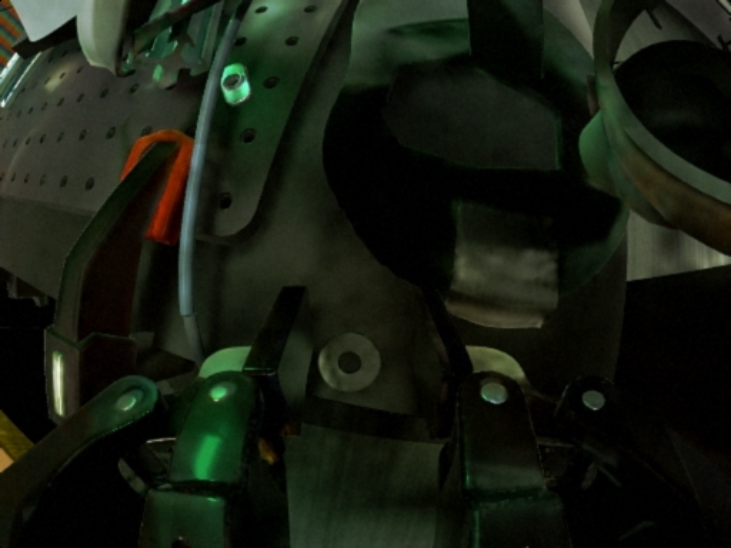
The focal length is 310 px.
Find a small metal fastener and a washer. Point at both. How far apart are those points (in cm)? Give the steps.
Small metal fastener: pixel (234, 72), depth ≈ 9.9 cm
Washer: pixel (324, 364), depth ≈ 9.7 cm
Difference in the image plane ≈ 11.6 cm
Depth difference = 9.9 - 9.7 = 0.2 cm
Straight-line distance = sqrt(difference in the image plane^2 + depth difference^2) = sqrt(11.6^2 + 0.2^2) = 11.6 cm
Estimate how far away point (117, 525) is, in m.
0.030
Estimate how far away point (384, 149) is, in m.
0.102
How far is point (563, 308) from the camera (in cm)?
10.2
